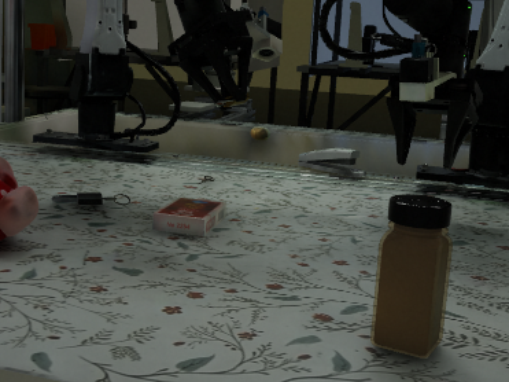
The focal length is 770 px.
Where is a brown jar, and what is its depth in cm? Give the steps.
Pixel: (421, 322)
Opposite edges: (403, 353), (417, 228)
Size in the image = sqrt((417 - 403)^2 + (353 - 228)^2) = 126 px
Real size ≈ 8.9 cm
Depth = focal length * real size / size in the image = 770 * 8.9 / 126 = 54.4 cm
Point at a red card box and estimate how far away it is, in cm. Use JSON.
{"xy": [184, 215], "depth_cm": 82.3}
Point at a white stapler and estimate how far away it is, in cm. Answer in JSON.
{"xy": [316, 155], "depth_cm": 120.4}
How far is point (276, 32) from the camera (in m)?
1.014
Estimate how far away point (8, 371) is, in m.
0.488
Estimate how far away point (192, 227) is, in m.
0.814
